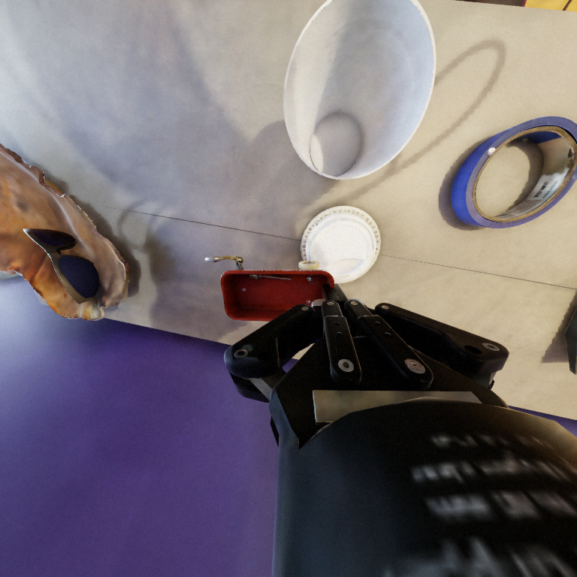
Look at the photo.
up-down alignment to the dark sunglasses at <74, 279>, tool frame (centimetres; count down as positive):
2.3
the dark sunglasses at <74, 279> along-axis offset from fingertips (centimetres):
8.9
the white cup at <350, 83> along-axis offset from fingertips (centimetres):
5.7
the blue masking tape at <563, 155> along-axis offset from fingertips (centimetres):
6.2
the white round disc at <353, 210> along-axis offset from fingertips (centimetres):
9.1
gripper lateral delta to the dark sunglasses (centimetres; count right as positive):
-35.5
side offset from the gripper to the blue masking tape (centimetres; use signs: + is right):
22.4
